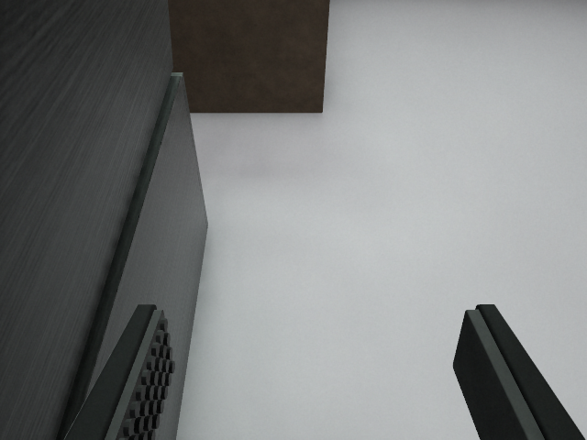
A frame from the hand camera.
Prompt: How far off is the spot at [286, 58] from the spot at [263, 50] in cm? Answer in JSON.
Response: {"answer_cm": 5.1}

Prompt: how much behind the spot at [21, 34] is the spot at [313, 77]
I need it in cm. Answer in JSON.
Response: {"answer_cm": 81.2}

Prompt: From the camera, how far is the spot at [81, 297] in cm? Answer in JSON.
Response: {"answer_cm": 32.9}

